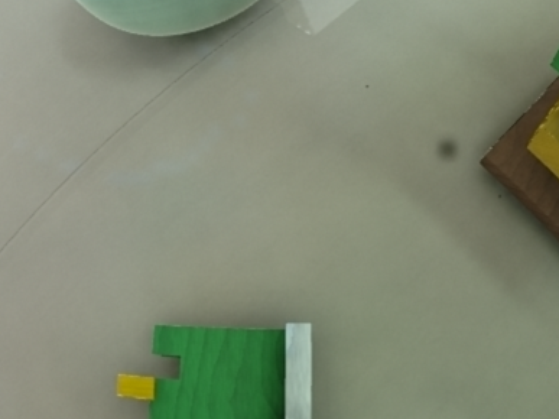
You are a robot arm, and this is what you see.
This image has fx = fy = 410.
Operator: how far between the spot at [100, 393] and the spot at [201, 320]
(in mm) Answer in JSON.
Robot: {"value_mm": 55}
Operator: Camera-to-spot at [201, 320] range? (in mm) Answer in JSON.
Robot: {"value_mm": 154}
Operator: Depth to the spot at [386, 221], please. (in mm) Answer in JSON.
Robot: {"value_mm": 158}
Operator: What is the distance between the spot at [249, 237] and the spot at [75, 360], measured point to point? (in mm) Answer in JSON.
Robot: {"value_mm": 92}
